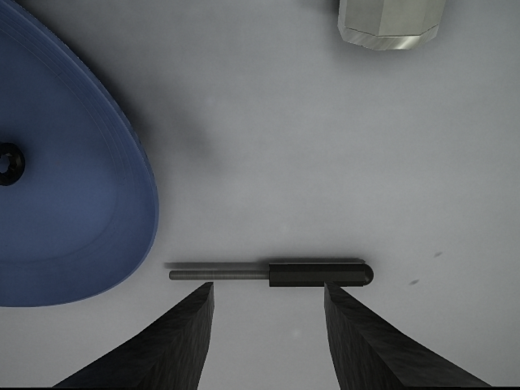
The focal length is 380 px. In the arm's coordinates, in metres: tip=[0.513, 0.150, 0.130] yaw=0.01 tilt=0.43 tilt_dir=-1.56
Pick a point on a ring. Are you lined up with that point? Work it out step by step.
Ring: pixel (16, 160)
Where the gripper would land: (267, 173)
Gap right in the picture: about -0.107 m
Gap up in the picture: about 0.017 m
Picture right, in the arm's axes = (cos(yaw), sin(yaw)) = (cos(0.01), sin(0.01)) = (1.000, 0.010)
Picture up, in the arm's axes = (-sin(yaw), cos(yaw)) = (-0.010, 1.000)
Move = gap right * picture right + gap up * picture up = -0.107 * (1.000, 0.010) + 0.017 * (-0.010, 1.000) = (-0.107, 0.016) m
Goal = tip + move = (0.513, 0.150) + (-0.107, 0.016) = (0.406, 0.166) m
Distance to move = sqrt((-0.107)^2 + 0.016^2) = 0.108 m
Lined up (within 0.02 m)? 0.108 >= 0.02, so no
